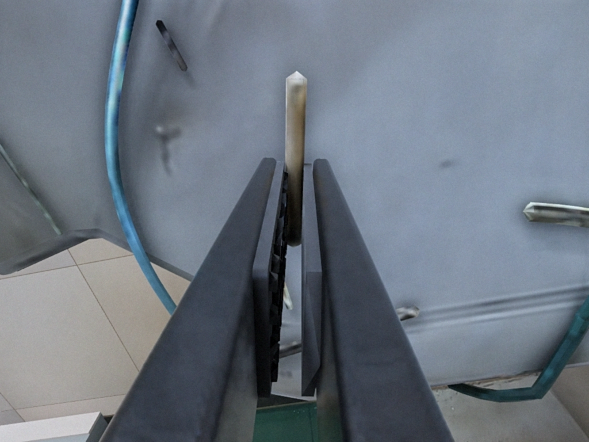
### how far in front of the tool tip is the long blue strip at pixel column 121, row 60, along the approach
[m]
0.03 m

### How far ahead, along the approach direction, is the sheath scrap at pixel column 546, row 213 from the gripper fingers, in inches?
1 in

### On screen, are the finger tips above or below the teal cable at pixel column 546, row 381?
above

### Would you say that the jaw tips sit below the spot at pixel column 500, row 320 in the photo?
no

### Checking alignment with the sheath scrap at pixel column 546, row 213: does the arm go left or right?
right

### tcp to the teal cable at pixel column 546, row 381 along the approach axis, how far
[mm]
27 mm

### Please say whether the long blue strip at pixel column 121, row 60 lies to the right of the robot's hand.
no

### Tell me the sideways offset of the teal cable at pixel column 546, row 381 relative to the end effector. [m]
right: 0.12 m

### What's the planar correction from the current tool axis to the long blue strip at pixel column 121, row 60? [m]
left: 0.05 m, then up: 0.04 m

